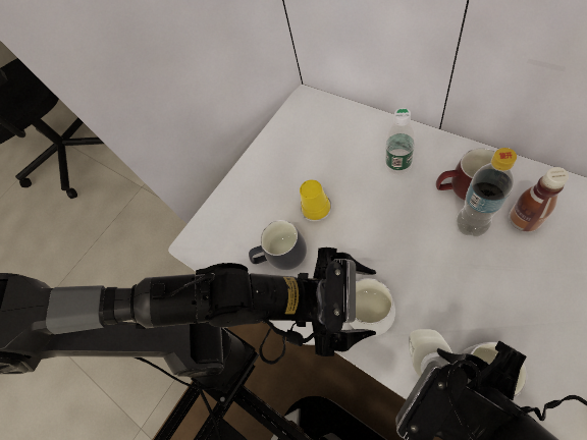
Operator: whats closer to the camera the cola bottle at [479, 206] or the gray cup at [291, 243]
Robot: That would be the cola bottle.
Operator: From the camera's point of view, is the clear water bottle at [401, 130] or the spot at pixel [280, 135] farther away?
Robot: Looks like the spot at pixel [280, 135].
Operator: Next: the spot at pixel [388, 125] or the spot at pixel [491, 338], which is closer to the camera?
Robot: The spot at pixel [491, 338] is nearer.
